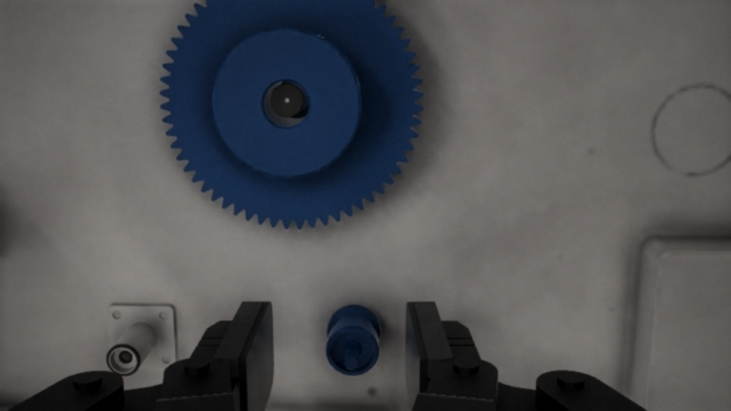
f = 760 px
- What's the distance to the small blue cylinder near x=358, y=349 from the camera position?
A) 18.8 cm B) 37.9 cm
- A
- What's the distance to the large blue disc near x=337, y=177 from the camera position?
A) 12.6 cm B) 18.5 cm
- B
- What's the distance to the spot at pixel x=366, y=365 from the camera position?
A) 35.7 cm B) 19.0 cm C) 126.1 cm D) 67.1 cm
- B
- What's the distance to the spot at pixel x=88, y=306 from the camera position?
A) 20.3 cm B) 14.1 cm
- A
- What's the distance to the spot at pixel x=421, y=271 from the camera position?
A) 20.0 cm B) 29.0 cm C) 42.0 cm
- A
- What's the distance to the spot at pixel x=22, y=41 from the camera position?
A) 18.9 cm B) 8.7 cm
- A
